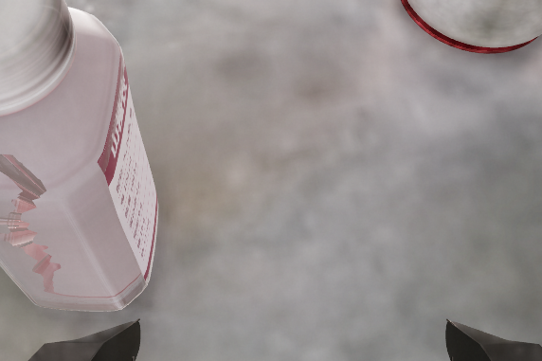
**Question:** Figure out if the end effector must move up or down in its own image frame to point at the spot at pixel [529, 30]. Use a full sentence.
**Answer:** For the fingers to point right at the spot at pixel [529, 30], the wrist-cam view says move up.

**Question:** Figure out if the end effector must move up or down in its own image frame to point at the spot at pixel [73, 41]. Use a full sentence.
**Answer:** For the fingers to point right at the spot at pixel [73, 41], the wrist-cam view says move up.

**Question:** whats the distance to the spot at pixel [143, 253] from the gripper fingers
Use a full sentence.
**Answer:** The Euclidean distance from the gripper fingertips to the spot at pixel [143, 253] is 108mm.

**Question:** What's the z-distance of the spot at pixel [529, 30] from the camera? Use a full sentence.
**Answer:** The camera is separated from the spot at pixel [529, 30] by 351mm.

**Question:** On which side, left or right, of the fingers is the spot at pixel [73, 41]? Use a full sentence.
**Answer:** Relative to my fingers, the spot at pixel [73, 41] is on my left.

**Question:** For alignment with the spot at pixel [529, 30], would you move the gripper left or right? Use a full sentence.
**Answer:** The spot at pixel [529, 30] is positioned to the gripper's right.

**Question:** Guess how far the spot at pixel [73, 41] is from the lens. Use a full sentence.
**Answer:** The range from the camera to the spot at pixel [73, 41] is 175mm.

